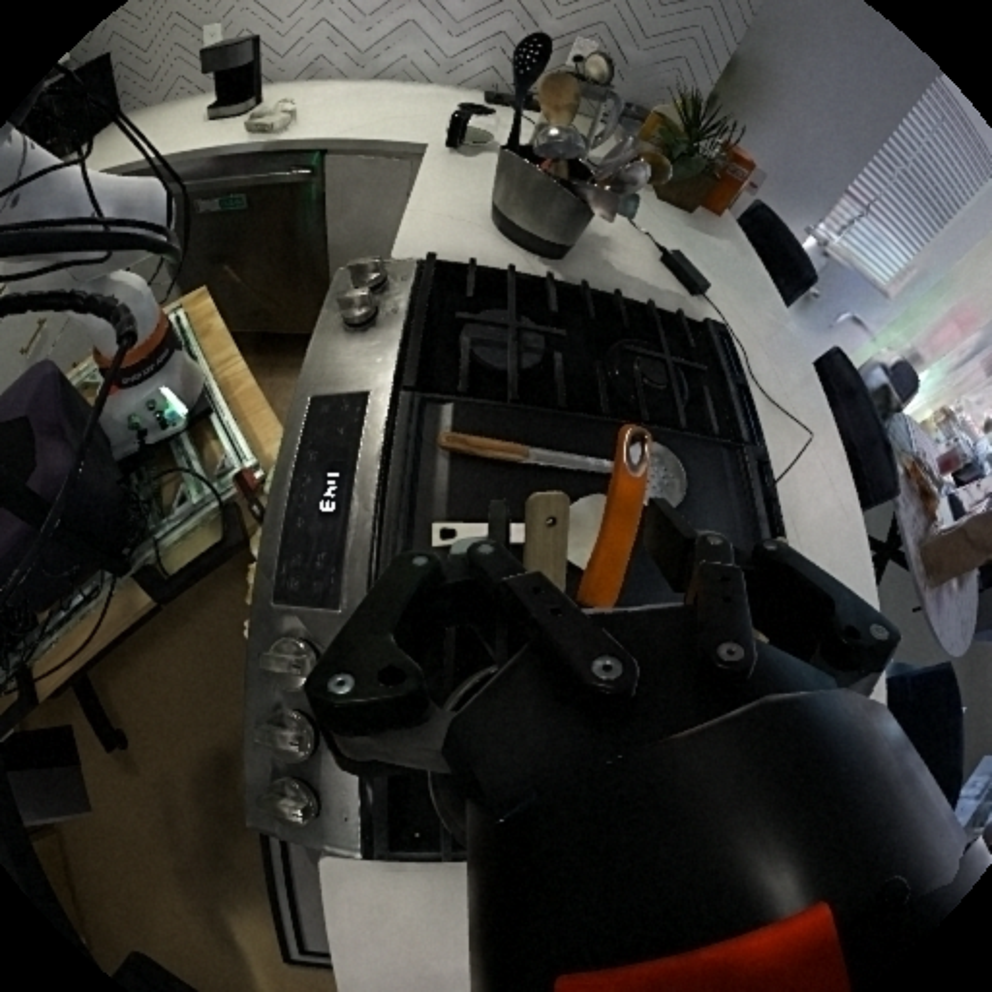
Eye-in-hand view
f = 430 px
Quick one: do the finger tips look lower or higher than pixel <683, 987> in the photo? higher
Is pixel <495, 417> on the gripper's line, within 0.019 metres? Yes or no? no
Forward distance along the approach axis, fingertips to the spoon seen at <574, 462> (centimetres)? 29.2 centimetres
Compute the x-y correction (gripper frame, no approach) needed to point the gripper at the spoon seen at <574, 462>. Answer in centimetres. right 5.7 centimetres and down 6.8 centimetres
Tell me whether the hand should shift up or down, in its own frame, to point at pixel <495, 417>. down
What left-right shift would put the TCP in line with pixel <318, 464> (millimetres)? left 227 millimetres
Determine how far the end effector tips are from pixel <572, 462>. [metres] 0.304 metres
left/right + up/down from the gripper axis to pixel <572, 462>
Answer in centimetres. right 5.4 centimetres and down 6.8 centimetres
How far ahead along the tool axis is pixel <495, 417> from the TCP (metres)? 0.318 metres
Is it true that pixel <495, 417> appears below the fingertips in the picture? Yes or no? no
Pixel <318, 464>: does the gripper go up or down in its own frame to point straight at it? down
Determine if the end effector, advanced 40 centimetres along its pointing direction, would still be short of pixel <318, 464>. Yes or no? no
